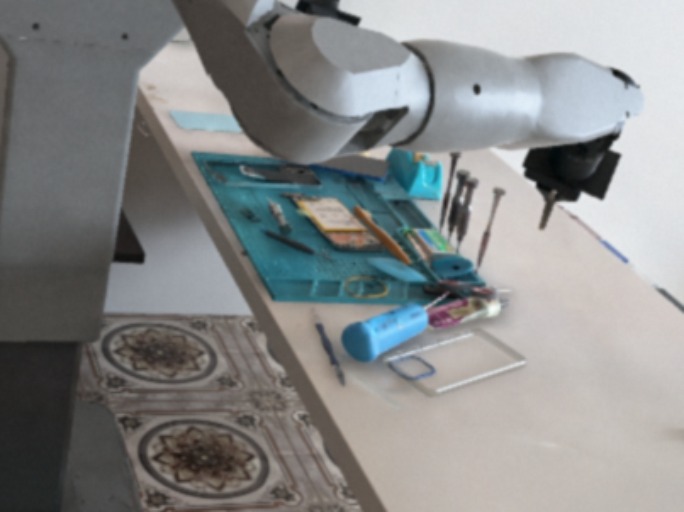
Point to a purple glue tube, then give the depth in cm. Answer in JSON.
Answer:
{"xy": [455, 314], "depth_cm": 139.9}

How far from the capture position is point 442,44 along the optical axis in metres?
1.079

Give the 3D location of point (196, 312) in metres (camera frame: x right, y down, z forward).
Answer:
(-0.359, 0.140, 2.896)

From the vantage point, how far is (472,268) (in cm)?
154.2

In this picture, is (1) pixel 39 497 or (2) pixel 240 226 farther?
(1) pixel 39 497

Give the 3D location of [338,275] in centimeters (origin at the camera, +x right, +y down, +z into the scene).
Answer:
(-0.4, 2.4, 146.0)

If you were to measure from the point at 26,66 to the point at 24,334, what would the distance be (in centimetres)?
37.2

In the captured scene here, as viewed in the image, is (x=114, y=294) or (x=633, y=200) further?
(x=633, y=200)

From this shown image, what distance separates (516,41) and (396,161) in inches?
46.51

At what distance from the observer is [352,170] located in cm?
176.4

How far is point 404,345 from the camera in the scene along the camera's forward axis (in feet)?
4.370

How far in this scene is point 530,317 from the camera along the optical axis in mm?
1469

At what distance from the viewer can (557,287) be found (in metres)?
1.575

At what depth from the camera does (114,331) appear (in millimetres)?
2739

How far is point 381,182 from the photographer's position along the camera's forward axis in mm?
1762

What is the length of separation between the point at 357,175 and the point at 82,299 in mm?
455

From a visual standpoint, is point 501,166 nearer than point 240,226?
No

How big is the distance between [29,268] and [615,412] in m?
0.748

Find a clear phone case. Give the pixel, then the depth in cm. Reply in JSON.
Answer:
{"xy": [479, 360], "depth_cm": 133.3}
